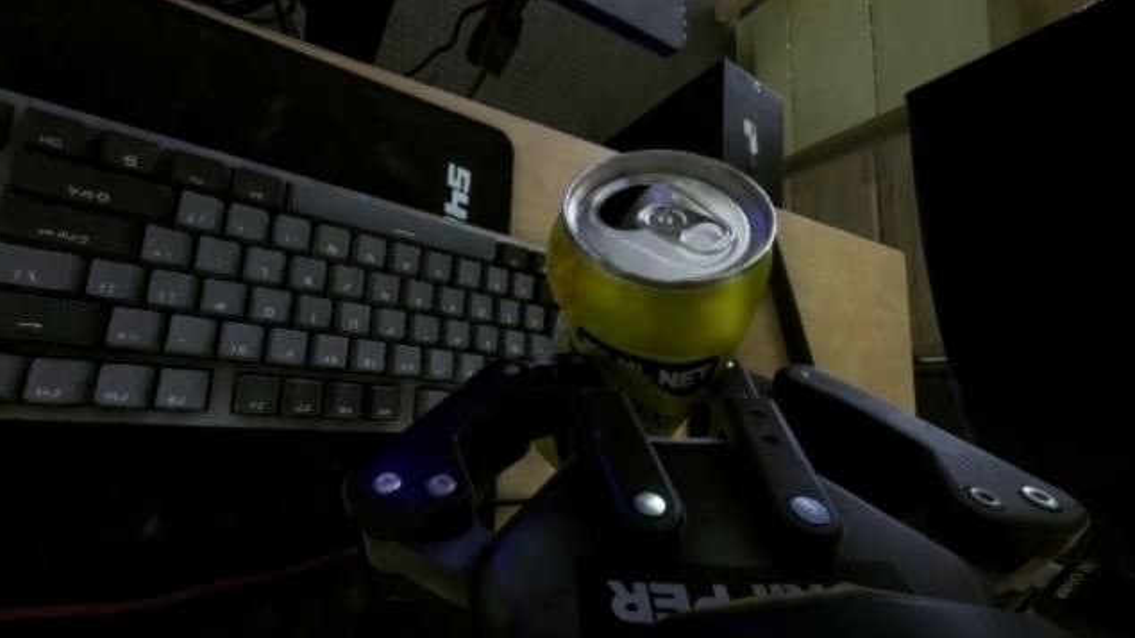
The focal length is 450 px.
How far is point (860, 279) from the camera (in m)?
0.596
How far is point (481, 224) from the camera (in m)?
0.308
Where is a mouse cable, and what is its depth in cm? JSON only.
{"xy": [13, 613], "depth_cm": 17.7}
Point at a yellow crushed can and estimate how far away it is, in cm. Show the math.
Location: (678, 245)
Opposite edges: (546, 248), (751, 323)
Span in pixels = sqrt((751 - 546)**2 + (323 - 248)**2) = 218 px
Physical span ~ 5.6 cm
Depth = focal length * physical span / span in pixels = 450 * 5.6 / 218 = 11.6 cm
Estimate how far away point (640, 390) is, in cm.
12.3
